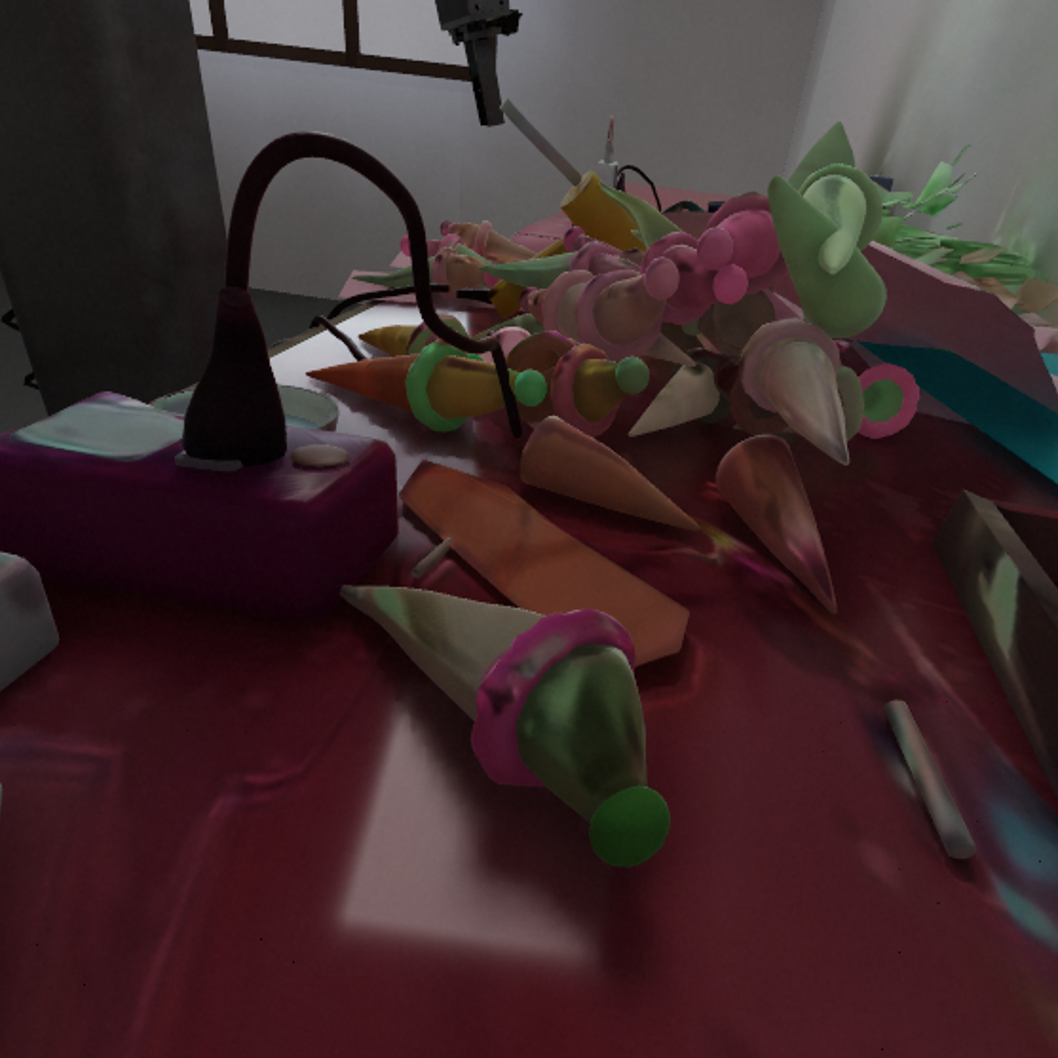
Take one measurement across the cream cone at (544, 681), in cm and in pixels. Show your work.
Actual size ≈ 3.8 cm
Edge pixels: (471, 742), (618, 621)
Size in pixels = √((618 - 471)² + (742 - 621)²) = 190 px
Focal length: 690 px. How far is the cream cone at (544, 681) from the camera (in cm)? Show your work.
Distance = focal length · actual size / size in pixels = 690 · 3.8 / 190 = 13.8 cm
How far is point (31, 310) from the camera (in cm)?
62.6
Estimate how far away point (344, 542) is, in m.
0.188
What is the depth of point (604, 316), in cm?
29.0
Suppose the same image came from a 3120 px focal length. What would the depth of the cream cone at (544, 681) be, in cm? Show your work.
Distance = focal length · actual size / size in pixels = 3120 · 3.8 / 190 = 62.4 cm
